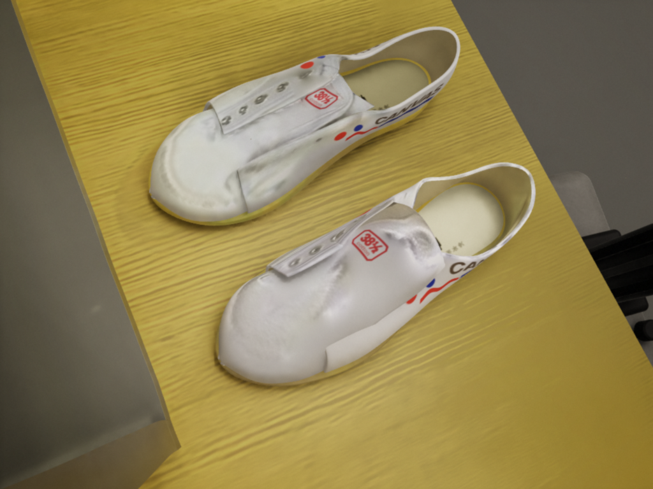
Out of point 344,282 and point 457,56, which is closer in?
point 344,282
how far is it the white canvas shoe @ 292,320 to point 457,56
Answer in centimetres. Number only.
24.3
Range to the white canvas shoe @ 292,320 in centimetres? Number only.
34.8
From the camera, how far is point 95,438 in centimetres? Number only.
24.1
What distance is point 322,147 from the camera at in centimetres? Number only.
36.9
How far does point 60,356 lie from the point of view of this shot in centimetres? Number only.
24.7
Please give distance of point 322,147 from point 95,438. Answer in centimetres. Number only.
22.6
